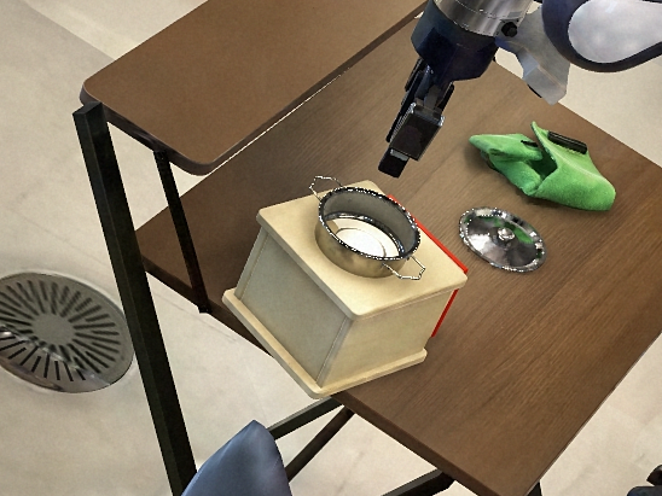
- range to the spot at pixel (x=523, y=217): 8.3 ft.
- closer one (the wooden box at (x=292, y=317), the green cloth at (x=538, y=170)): The wooden box.
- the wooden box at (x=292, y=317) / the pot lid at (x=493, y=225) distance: 1.2 ft.
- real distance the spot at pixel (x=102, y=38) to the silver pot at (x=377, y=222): 5.3 ft.
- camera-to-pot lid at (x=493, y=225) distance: 8.2 ft.
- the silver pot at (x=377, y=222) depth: 7.3 ft.
